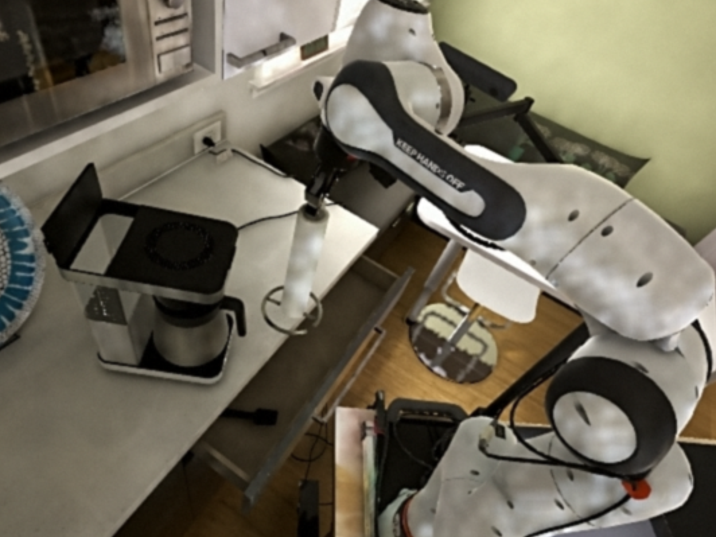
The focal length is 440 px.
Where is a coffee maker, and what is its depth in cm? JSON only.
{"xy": [183, 350], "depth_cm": 87.9}
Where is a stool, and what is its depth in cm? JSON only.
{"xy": [466, 346], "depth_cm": 232.5}
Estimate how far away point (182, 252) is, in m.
0.740
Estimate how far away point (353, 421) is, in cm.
110.0
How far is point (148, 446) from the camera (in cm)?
85.8
